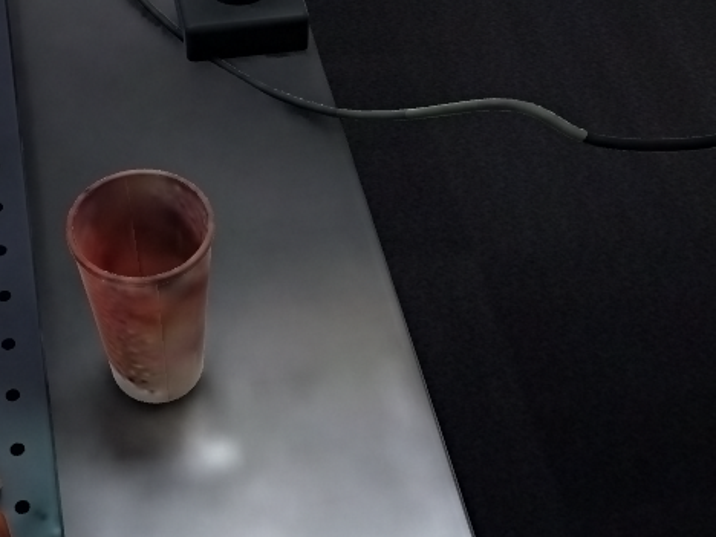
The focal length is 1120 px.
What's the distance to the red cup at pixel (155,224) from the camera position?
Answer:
approx. 430 millimeters
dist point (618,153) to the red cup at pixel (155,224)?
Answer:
approx. 1301 millimeters
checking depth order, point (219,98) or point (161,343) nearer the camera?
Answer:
point (161,343)
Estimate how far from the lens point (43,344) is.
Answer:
approx. 463 millimeters
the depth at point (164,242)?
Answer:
approx. 436 millimeters
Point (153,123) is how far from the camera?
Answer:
approx. 557 millimeters
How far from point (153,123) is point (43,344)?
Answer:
approx. 143 millimeters
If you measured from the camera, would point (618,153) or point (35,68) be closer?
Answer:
point (35,68)
